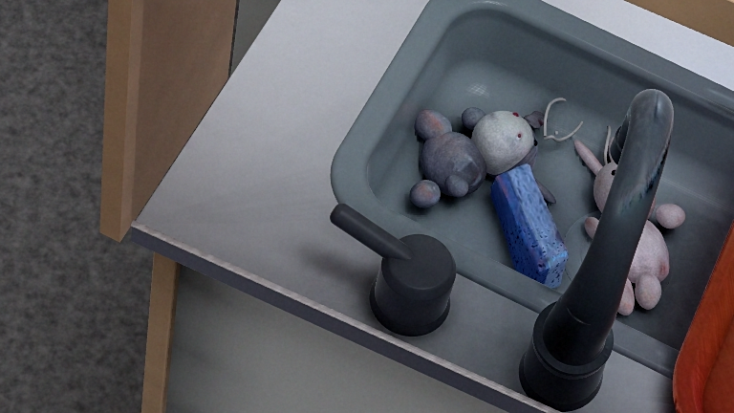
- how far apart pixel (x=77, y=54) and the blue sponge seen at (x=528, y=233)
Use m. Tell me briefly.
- 1.0 m
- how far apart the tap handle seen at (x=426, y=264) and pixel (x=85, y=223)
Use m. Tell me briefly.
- 0.9 m
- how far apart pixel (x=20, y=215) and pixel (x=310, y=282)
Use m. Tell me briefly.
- 0.9 m
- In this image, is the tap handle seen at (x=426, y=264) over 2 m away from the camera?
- no
